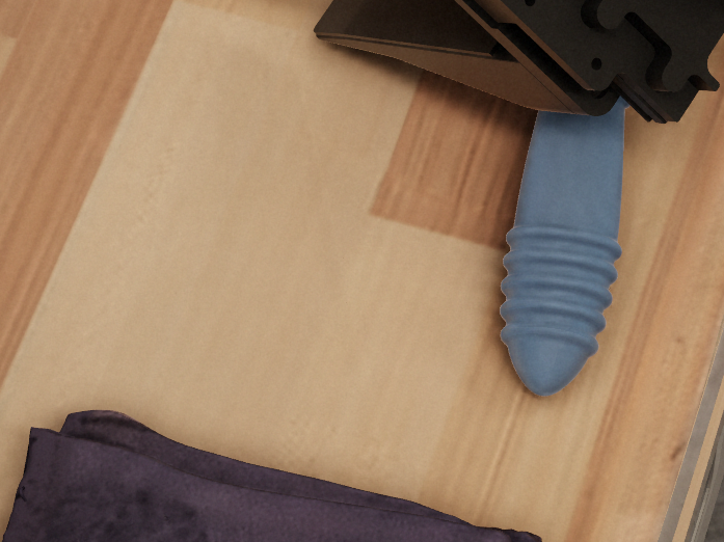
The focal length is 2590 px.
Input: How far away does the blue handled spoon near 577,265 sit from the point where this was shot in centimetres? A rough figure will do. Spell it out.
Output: fifty-three centimetres
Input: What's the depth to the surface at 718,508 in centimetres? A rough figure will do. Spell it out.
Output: one hundred seventeen centimetres
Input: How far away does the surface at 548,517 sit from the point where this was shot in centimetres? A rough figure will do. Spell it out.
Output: fifty-two centimetres
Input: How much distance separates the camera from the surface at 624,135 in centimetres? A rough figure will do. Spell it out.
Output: fifty-seven centimetres
